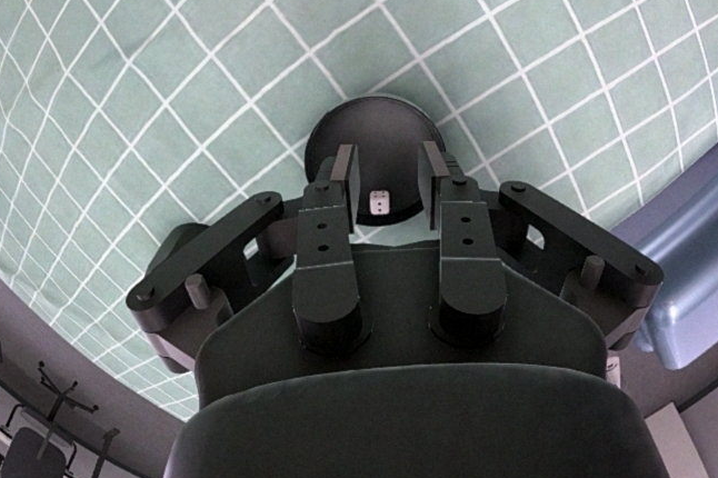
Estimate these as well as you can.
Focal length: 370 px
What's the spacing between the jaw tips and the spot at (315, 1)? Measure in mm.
Close to 105 millimetres.
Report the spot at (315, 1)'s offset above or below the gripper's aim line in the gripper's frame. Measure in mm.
Move the gripper 72 millimetres up.
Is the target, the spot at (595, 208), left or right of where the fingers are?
right
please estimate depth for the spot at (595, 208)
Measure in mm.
Roughly 243 millimetres.
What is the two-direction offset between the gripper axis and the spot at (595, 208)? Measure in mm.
The gripper should go 153 millimetres right and 60 millimetres down.
